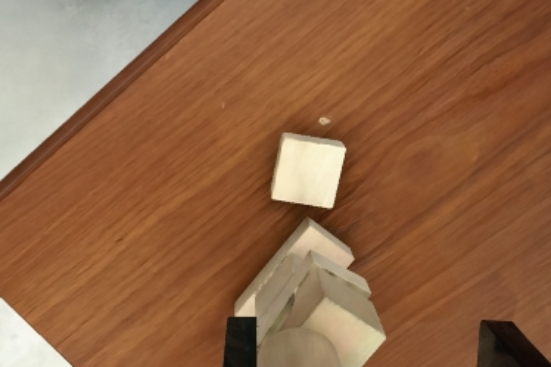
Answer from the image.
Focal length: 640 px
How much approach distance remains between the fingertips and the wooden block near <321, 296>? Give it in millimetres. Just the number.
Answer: 70
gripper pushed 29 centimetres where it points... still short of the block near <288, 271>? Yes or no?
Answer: No
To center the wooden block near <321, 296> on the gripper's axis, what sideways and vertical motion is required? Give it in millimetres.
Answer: 3 to the left, 15 down
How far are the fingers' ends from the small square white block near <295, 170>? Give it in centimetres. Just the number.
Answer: 14
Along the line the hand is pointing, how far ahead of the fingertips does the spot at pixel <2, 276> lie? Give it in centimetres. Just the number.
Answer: 16
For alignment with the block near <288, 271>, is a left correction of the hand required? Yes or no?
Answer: Yes
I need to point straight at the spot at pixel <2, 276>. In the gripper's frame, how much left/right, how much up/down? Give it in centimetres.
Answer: 16 to the left, 4 down
